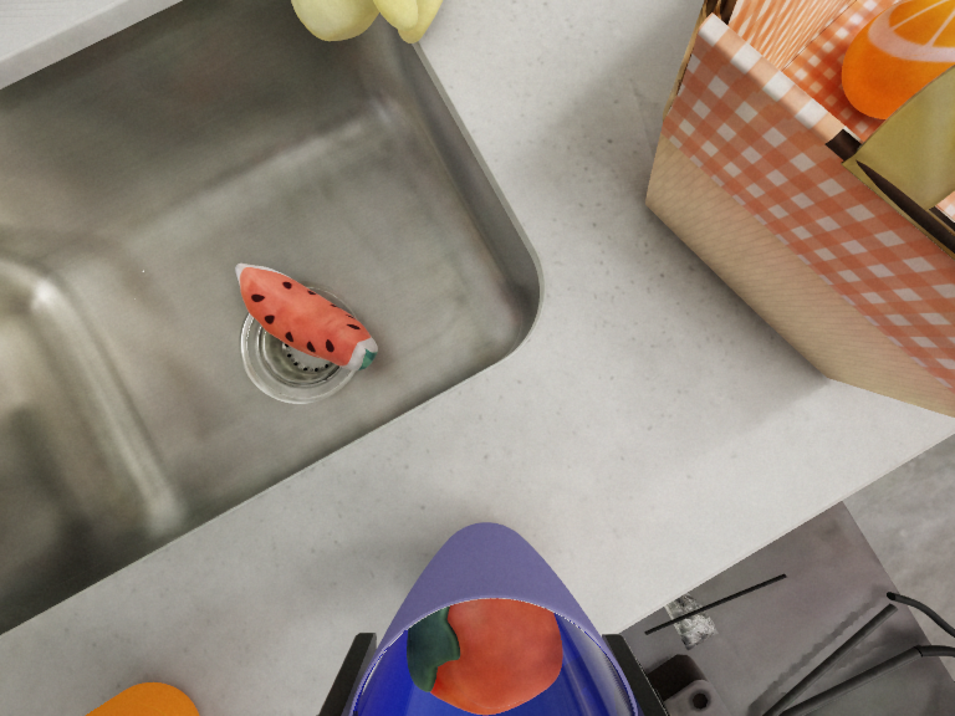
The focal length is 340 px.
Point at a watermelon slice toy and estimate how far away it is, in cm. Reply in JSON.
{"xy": [264, 285], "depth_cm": 27.9}
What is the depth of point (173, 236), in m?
0.32
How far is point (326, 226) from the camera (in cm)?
33.0
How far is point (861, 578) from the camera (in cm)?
24.2
